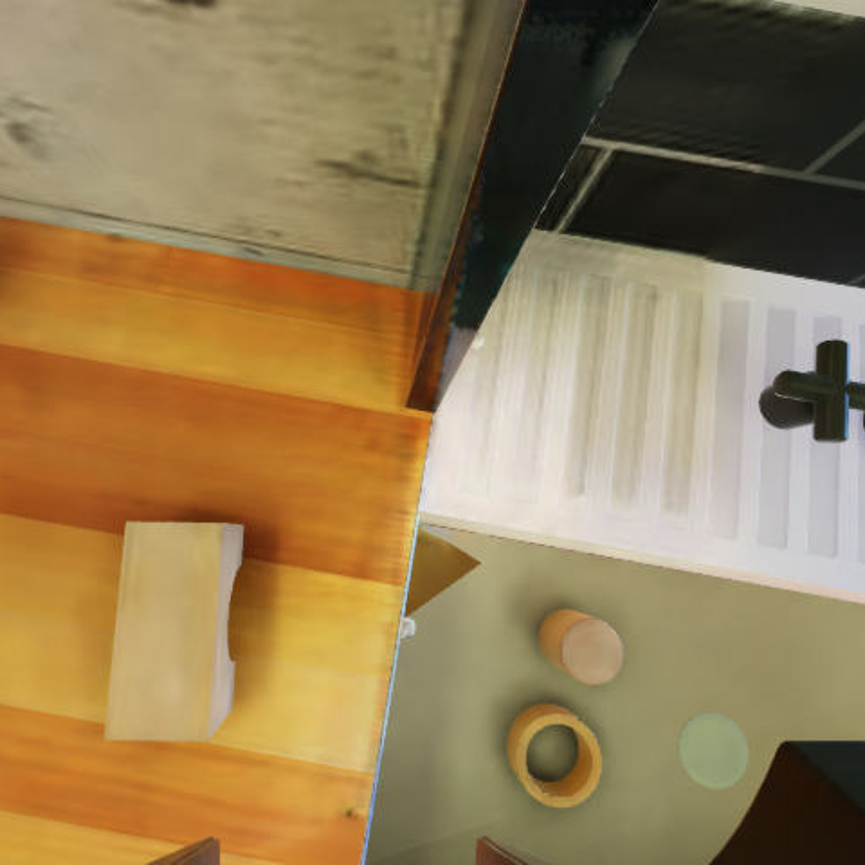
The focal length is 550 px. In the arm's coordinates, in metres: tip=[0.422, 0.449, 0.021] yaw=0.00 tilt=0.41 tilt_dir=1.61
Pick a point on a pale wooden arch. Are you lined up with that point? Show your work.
Pale wooden arch: pixel (152, 658)
Going straight down, the gripper lands at: (351, 768)
Gap right in the image: about -0.057 m
Gap up in the image: about 0.040 m
Image right, in the arm's axes = (cos(yaw), sin(yaw)) = (cos(0.00), sin(0.00)) = (1.000, 0.000)
Image up, in the arm's axes = (-sin(yaw), cos(yaw)) = (0.000, 1.000)
Move = gap right * image right + gap up * image up = -0.057 * (1.000, 0.000) + 0.040 * (0.000, 1.000) = (-0.057, 0.040) m
New position = tip + move = (0.422, 0.449) + (-0.057, 0.040) = (0.365, 0.489) m
Length of the move = sqrt((-0.057)^2 + 0.040^2) = 0.070 m
Lined up (within 0.02 m)? 0.070 >= 0.02, so no
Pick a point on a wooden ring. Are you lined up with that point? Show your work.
Wooden ring: pixel (584, 779)
Going straight down, the gripper lands at: (351, 768)
Gap right in the image: about 0.107 m
Gap up in the image: about -0.034 m
Image right, in the arm's axes = (cos(yaw), sin(yaw)) = (cos(0.00), sin(0.00)) = (1.000, 0.000)
Image up, in the arm's axes = (-sin(yaw), cos(yaw)) = (0.000, 1.000)
Move = gap right * image right + gap up * image up = 0.107 * (1.000, 0.000) + (-0.034) * (0.000, 1.000) = (0.107, -0.034) m
New position = tip + move = (0.422, 0.449) + (0.107, -0.034) = (0.529, 0.415) m
Length of the move = sqrt(0.107^2 + (-0.034)^2) = 0.112 m
Lined up (within 0.02 m)? 0.112 >= 0.02, so no
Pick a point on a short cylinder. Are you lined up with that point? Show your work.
Short cylinder: pixel (593, 647)
Going straight down, the gripper lands at: (351, 768)
Gap right in the image: about 0.107 m
Gap up in the image: about 0.027 m
Image right, in the arm's axes = (cos(yaw), sin(yaw)) = (cos(0.00), sin(0.00)) = (1.000, 0.000)
Image up, in the arm's axes = (-sin(yaw), cos(yaw)) = (0.000, 1.000)
Move = gap right * image right + gap up * image up = 0.107 * (1.000, 0.000) + 0.027 * (0.000, 1.000) = (0.107, 0.027) m
New position = tip + move = (0.422, 0.449) + (0.107, 0.027) = (0.529, 0.476) m
Length of the move = sqrt(0.107^2 + 0.027^2) = 0.110 m
Lined up (within 0.02 m)? 0.110 >= 0.02, so no
